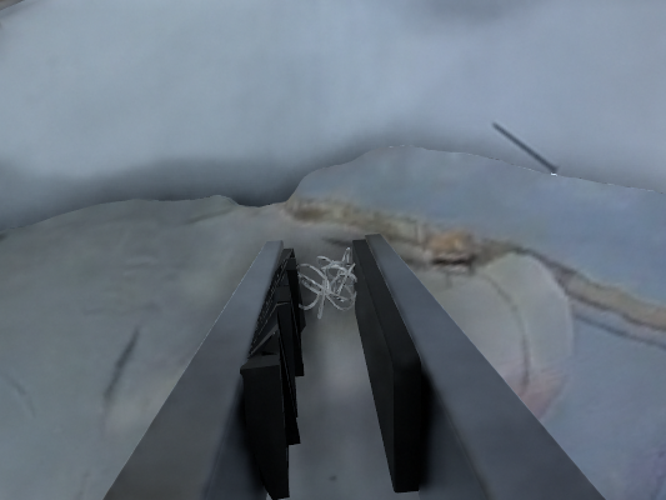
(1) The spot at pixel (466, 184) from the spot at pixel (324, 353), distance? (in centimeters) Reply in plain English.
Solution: It comes to 5.4 centimetres.
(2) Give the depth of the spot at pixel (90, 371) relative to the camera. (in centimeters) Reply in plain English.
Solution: About 8.8 centimetres.
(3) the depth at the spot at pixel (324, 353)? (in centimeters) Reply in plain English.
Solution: Roughly 8.9 centimetres.
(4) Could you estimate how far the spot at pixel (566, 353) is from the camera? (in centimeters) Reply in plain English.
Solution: It's about 9.0 centimetres away.
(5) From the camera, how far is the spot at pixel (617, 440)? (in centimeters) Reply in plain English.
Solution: It's about 9.2 centimetres away.
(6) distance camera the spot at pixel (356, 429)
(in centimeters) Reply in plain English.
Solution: 9.1 centimetres.
